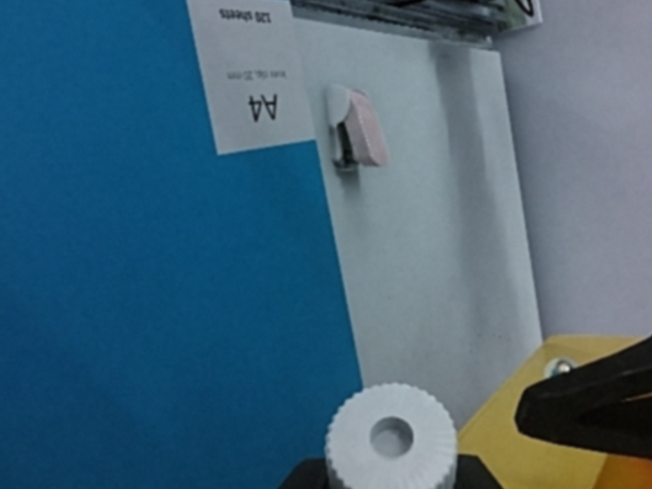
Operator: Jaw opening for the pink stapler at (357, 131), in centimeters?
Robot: About 3.5 centimeters.
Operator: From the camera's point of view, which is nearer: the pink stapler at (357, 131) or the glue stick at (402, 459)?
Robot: the glue stick
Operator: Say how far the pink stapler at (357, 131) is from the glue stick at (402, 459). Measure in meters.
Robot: Looks like 0.329 meters.
